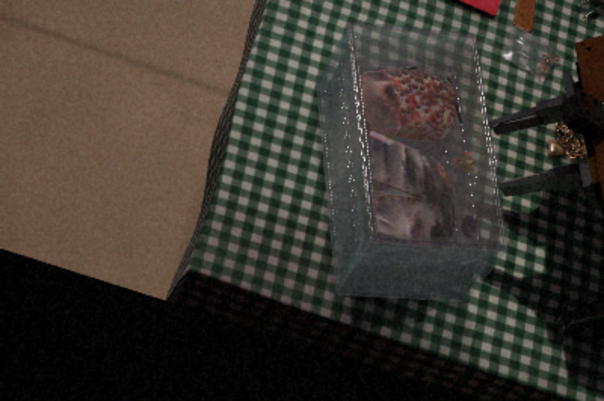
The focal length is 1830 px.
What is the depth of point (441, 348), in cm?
145.5
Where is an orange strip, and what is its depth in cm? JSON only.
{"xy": [524, 2], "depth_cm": 166.5}
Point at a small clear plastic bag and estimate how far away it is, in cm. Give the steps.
Location: (520, 41)
Edge pixels: (507, 39), (551, 66)
Size in pixels = √((551 - 507)² + (66 - 39)²) = 52 px
Real size ≈ 4.6 cm
Distance = focal length × real size / size in pixels = 1830 × 4.6 / 52 = 161.9 cm
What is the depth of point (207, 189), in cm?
151.8
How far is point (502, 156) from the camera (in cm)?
157.1
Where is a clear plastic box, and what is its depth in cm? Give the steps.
Location: (437, 130)
Edge pixels: (398, 25), (424, 299)
Size in pixels = √((424 - 398)² + (299 - 25)²) = 275 px
Real size ≈ 22.2 cm
Distance = focal length × real size / size in pixels = 1830 × 22.2 / 275 = 147.7 cm
